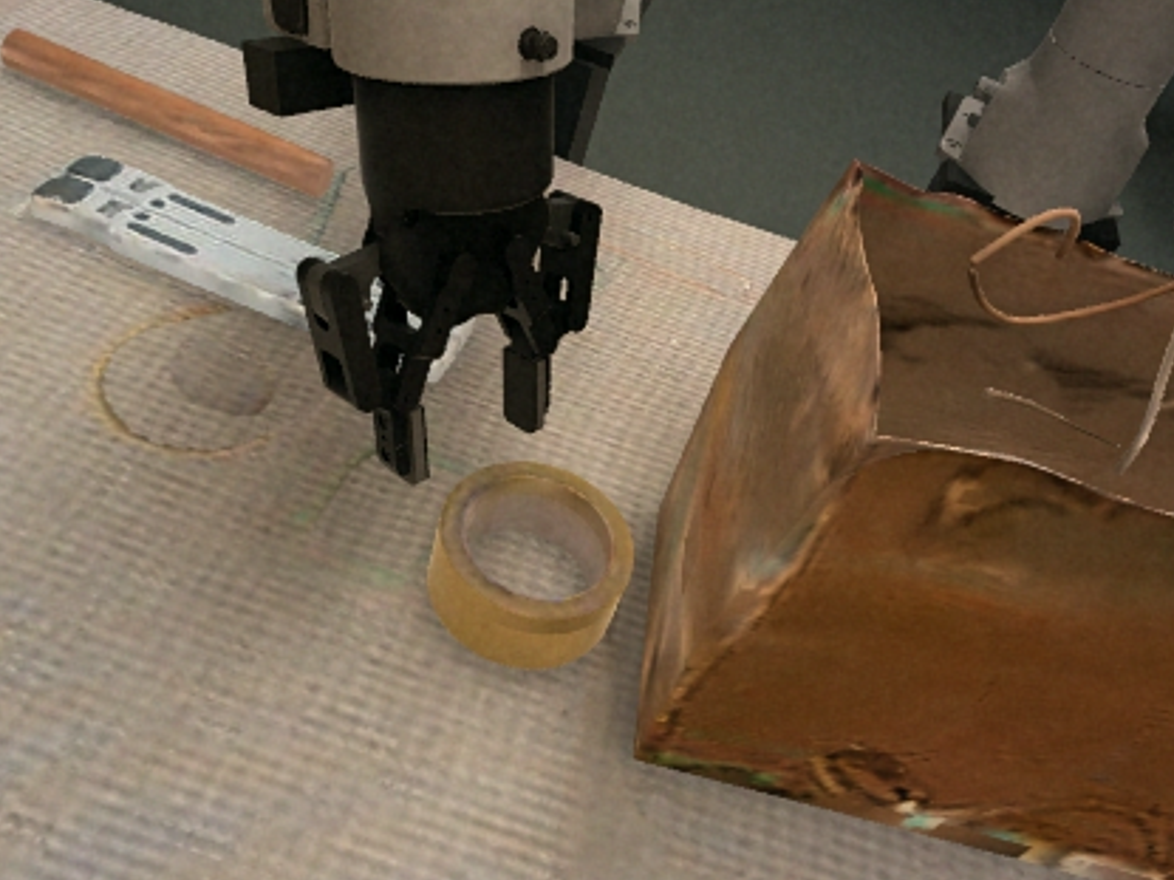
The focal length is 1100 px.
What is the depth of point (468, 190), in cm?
39.5
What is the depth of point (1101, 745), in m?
0.46
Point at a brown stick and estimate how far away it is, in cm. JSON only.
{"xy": [219, 128], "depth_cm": 76.0}
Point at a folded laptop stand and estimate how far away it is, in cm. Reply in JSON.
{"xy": [137, 213], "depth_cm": 69.2}
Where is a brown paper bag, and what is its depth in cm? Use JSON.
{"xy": [1042, 516], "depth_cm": 38.2}
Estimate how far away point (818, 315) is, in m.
0.42
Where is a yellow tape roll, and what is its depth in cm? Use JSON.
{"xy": [504, 640], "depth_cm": 53.1}
